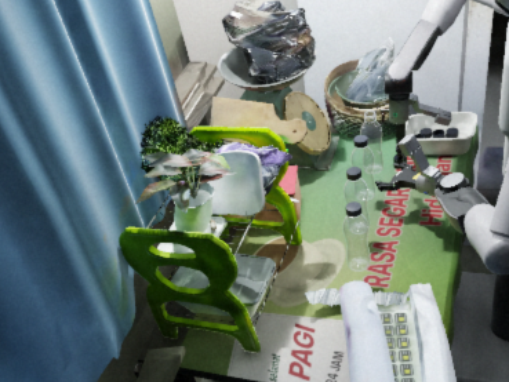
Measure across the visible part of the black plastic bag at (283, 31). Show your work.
Actual span ≈ 21.7 cm
Endpoints: (240, 48), (307, 23)
Span in pixels = sqrt((307 - 240)^2 + (48 - 23)^2) = 72 px
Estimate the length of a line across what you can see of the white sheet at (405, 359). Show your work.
Actual span ≈ 22.7 cm
Endpoints: (350, 378), (448, 346)
Span in pixels = sqrt((448 - 350)^2 + (378 - 346)^2) = 103 px
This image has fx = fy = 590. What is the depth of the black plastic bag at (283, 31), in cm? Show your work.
Distance = focal length * actual span / span in pixels = 590 * 21.7 / 72 = 177.8 cm
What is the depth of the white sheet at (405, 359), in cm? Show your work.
Distance = focal length * actual span / span in pixels = 590 * 22.7 / 103 = 130.0 cm
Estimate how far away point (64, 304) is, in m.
1.162
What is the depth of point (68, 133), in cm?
118.3
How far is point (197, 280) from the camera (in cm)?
151.6
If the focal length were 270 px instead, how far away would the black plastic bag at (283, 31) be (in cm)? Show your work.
Distance = focal length * actual span / span in pixels = 270 * 21.7 / 72 = 81.4 cm
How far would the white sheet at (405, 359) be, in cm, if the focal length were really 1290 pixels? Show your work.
Distance = focal length * actual span / span in pixels = 1290 * 22.7 / 103 = 284.3 cm
